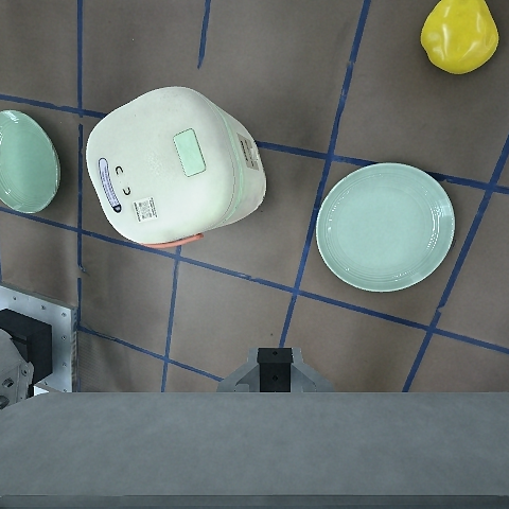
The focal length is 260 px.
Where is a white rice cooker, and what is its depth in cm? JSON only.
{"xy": [182, 170], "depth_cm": 29.0}
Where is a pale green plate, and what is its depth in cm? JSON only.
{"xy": [399, 212], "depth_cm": 41.4}
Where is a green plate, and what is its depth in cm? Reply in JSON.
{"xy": [14, 161], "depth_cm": 56.5}
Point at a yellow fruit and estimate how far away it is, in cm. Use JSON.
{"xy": [453, 44], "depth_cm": 32.3}
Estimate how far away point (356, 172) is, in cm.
39.7
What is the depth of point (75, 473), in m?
0.072
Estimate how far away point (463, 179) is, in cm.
39.1
